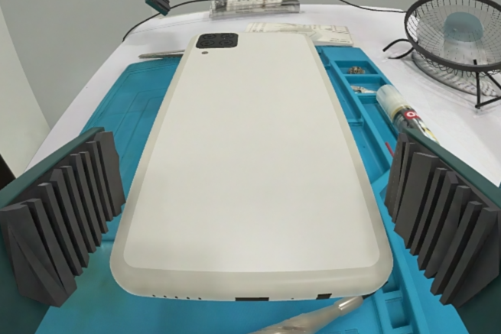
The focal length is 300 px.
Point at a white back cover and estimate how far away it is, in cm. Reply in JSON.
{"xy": [270, 182], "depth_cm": 9.0}
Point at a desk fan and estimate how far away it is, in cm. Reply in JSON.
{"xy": [479, 36], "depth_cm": 25.0}
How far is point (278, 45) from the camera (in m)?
0.163
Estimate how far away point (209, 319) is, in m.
0.129
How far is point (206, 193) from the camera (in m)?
0.087
